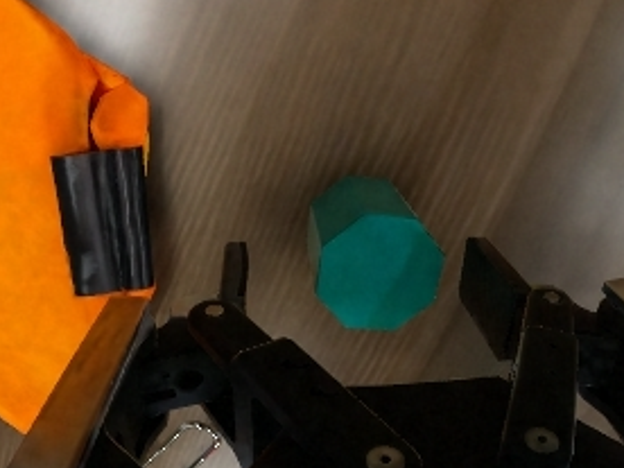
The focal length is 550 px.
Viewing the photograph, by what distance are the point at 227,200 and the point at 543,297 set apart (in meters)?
0.111

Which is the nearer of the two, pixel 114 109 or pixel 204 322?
pixel 204 322

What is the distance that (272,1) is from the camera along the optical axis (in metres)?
0.165

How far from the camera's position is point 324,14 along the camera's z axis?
0.552 feet

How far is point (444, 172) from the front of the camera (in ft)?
0.630

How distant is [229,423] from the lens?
0.115 metres

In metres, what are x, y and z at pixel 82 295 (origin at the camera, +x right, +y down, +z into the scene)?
(-0.078, 0.021, 0.173)

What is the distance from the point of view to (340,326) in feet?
0.698

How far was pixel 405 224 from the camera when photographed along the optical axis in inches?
6.08

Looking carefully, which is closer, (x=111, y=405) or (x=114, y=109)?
(x=111, y=405)

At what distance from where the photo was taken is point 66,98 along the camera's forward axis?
0.153 meters

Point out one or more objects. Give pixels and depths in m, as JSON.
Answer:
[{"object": "orange folded cloth", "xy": [3, 261], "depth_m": 0.170}, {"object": "green octagonal block", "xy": [369, 270], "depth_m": 0.159}]

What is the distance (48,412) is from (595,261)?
0.695 ft

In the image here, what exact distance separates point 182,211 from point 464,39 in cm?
11.6

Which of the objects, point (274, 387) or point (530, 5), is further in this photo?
point (530, 5)

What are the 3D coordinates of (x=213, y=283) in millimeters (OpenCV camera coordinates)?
(-37, 19, 201)

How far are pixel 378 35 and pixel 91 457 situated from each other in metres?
0.151

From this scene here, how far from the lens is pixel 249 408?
0.096m
